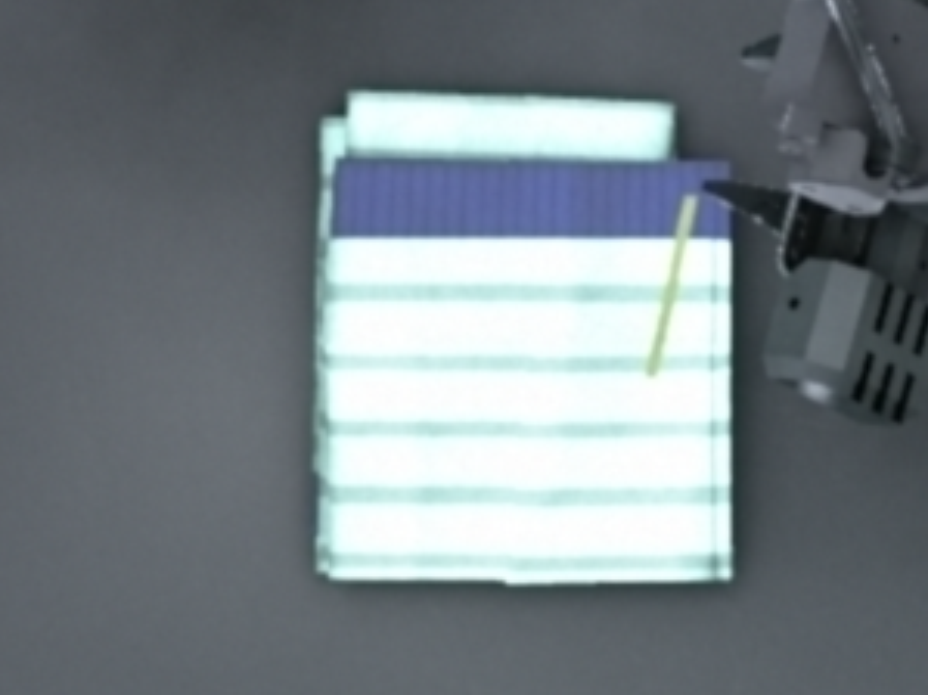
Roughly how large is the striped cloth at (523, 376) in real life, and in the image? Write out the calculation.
Real size ≈ 19.0 cm
Endpoints: (519, 582), (530, 96)
Apparent size = √((530 - 519)² + (582 - 96)²) = 486 px
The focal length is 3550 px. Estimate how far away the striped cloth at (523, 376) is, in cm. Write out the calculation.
Depth = focal length · real size / apparent size = 3550 · 19.0 / 486 = 138.8 cm
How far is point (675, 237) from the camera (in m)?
1.373
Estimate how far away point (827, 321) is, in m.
1.130
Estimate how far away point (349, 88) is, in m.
1.409
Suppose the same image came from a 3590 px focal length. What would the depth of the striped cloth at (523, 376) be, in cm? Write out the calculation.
Depth = focal length · real size / apparent size = 3590 · 19.0 / 486 = 140.3 cm
